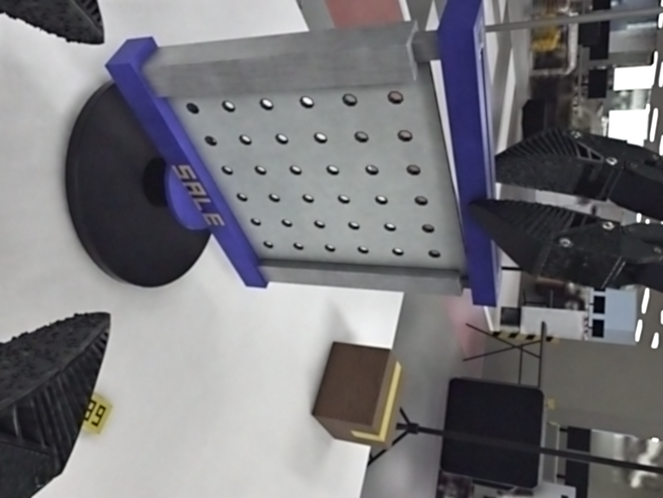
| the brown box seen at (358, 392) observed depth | 70.0 cm. |
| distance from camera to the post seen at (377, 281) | 42.2 cm. |
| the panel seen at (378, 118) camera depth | 31.7 cm. |
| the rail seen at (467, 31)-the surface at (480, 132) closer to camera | The rail seen at (467, 31). |
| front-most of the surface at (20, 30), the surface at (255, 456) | The surface at (20, 30). |
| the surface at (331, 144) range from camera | 34.2 cm. |
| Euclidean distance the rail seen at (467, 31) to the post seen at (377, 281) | 20.7 cm. |
